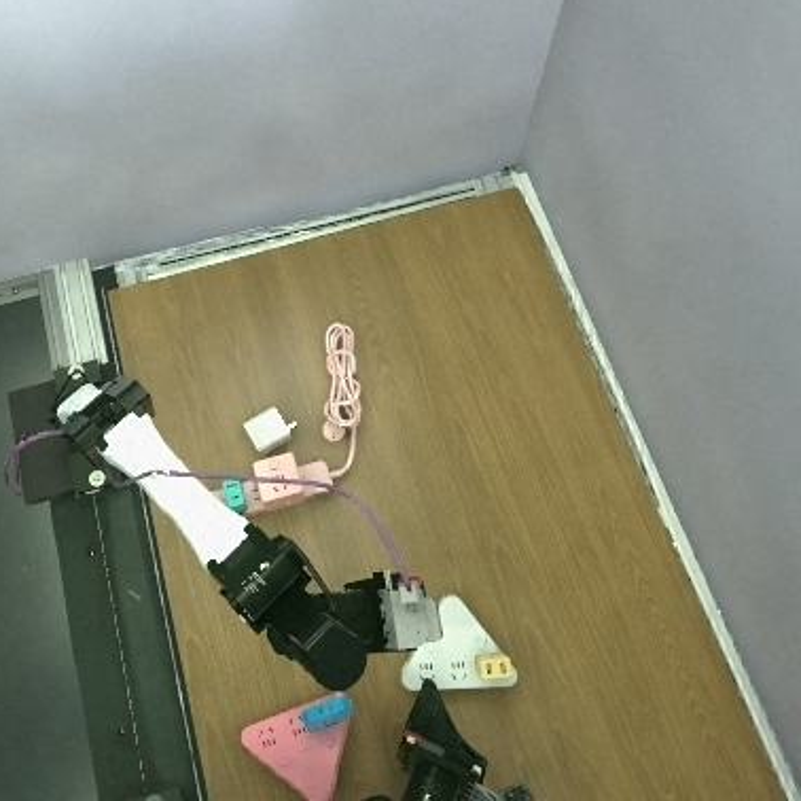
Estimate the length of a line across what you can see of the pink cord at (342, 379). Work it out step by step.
True size ≈ 18.3 cm
Endpoints: (341, 438), (344, 324)
Size in pixels = sqrt((344 - 341)^2 + (438 - 324)^2) = 114 px
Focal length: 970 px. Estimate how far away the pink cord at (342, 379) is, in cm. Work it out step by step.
Distance = focal length * true size / size in pixels = 970 * 18.3 / 114 = 155.7 cm
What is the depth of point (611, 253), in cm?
137.3
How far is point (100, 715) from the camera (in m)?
1.310
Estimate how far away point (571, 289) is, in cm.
152.2
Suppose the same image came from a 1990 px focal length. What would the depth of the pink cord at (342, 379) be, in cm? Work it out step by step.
Distance = focal length * true size / size in pixels = 1990 * 18.3 / 114 = 319.4 cm
